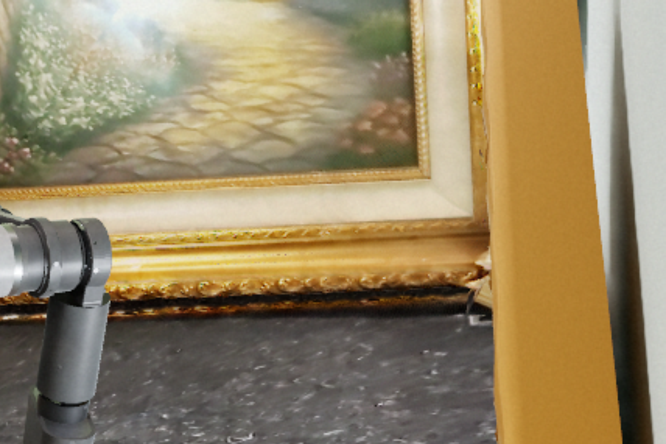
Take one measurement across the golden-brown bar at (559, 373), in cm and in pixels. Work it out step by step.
True span ≈ 4.2 cm
Opposite edges: (495, 379), (614, 369)
Span in pixels = √((614 - 495)² + (379 - 369)²) = 119 px
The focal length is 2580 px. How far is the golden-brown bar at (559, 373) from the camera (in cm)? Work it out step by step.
Distance from the camera = focal length × true span / span in pixels = 2580 × 4.2 / 119 = 91.1 cm
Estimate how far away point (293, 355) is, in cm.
258.2
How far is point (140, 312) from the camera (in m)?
2.679
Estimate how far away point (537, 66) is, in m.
1.099
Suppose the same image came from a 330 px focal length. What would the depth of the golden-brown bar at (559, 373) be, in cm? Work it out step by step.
Distance from the camera = focal length × true span / span in pixels = 330 × 4.2 / 119 = 11.6 cm
